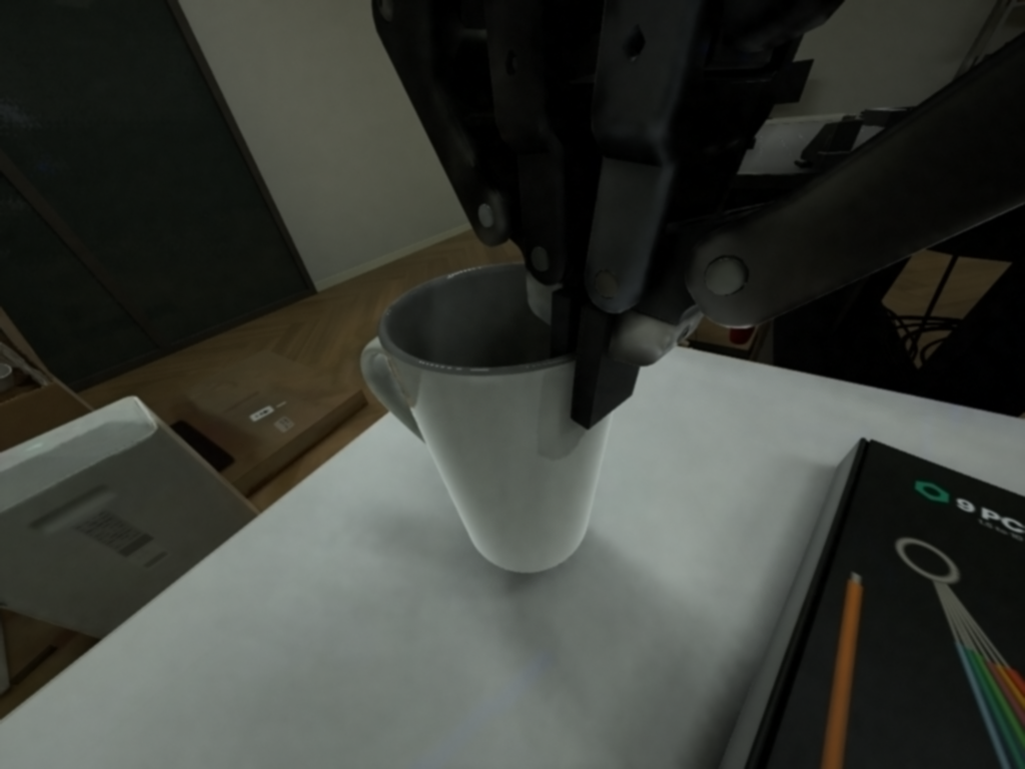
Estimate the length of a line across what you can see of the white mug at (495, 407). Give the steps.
Real size ≈ 13.7 cm
Edges: (421, 283), (578, 545)
Apparent size = √((578 - 421)² + (545 - 283)²) = 305 px
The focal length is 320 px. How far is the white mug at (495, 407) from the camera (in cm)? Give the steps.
Distance from the camera = focal length · real size / apparent size = 320 · 13.7 / 305 = 14.4 cm
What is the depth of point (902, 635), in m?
0.133
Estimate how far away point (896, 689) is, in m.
0.121
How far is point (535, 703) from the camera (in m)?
0.149
